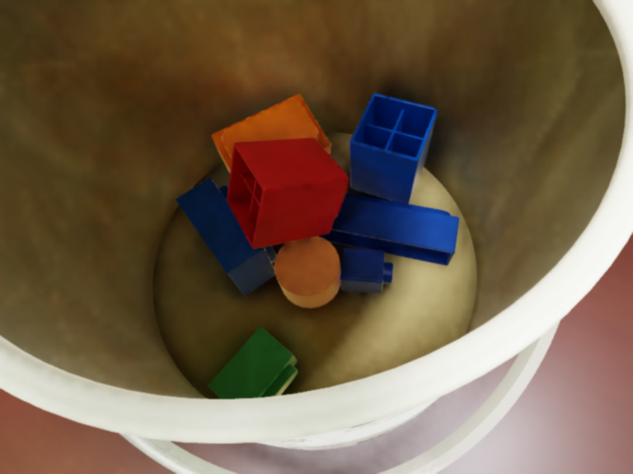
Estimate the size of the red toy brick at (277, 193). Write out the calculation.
Physical size ≈ 5.4 cm
Endpoints: (227, 196), (347, 189)
Size in the image = √((347 − 227)² + (196 − 189)²) = 120 px
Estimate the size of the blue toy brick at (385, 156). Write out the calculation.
Physical size ≈ 4.8 cm
Endpoints: (376, 195), (400, 99)
Size in the image = √((400 − 376)² + (195 − 99)²) = 99 px
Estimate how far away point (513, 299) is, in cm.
11.0
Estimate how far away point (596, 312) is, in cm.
19.7
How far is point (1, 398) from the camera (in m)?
0.20
